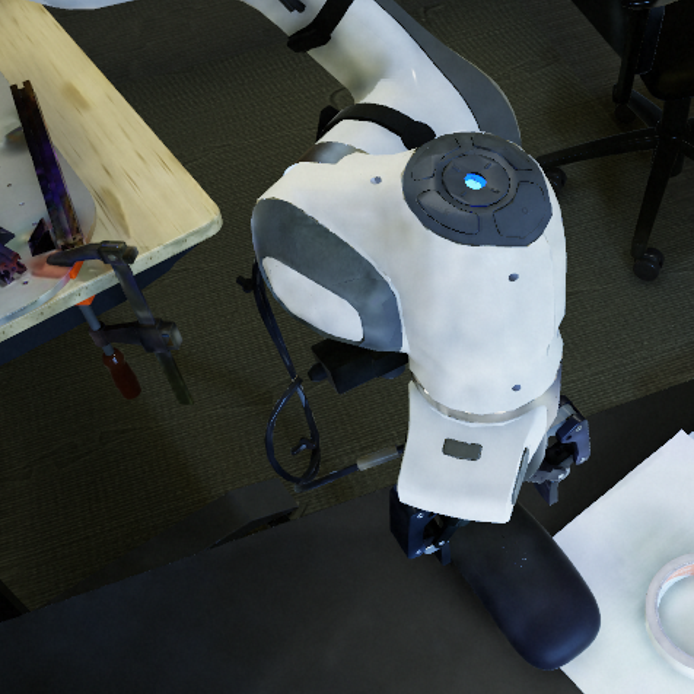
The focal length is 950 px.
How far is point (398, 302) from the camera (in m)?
0.480
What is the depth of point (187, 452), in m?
1.771
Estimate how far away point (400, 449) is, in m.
0.576
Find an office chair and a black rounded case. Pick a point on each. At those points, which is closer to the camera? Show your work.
Office chair: at (683, 2), depth: about 173.5 cm
Black rounded case: at (540, 604), depth: about 71.4 cm
Comparison: 71.4 < 173.5
Closer to the camera: black rounded case
